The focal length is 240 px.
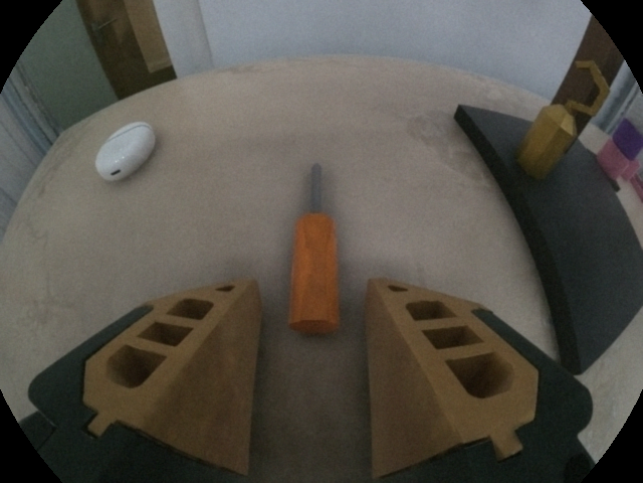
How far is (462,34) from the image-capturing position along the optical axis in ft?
0.744

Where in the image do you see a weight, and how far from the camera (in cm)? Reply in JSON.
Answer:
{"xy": [557, 141], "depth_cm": 7.8}

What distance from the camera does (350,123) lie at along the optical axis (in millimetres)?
141

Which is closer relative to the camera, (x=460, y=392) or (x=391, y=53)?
(x=460, y=392)

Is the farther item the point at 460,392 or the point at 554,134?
the point at 554,134

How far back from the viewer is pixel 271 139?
0.437ft

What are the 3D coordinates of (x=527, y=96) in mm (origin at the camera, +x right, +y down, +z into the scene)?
(288, -202, 209)

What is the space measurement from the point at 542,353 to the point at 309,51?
383mm

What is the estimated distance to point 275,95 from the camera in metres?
0.161

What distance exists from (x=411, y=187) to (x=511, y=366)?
10.1cm

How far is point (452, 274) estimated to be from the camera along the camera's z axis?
3.66 inches

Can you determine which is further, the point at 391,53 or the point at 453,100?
the point at 391,53

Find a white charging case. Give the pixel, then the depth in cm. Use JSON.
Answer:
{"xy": [132, 154], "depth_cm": 11.4}

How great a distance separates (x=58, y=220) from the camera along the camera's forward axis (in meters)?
0.110

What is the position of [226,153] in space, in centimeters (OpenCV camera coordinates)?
(-5.5, -5.1, 12.9)

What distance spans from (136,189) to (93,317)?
0.080 metres

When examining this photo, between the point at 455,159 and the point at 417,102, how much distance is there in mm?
67

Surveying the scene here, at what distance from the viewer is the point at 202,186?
11.7 cm

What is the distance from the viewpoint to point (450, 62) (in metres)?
0.274
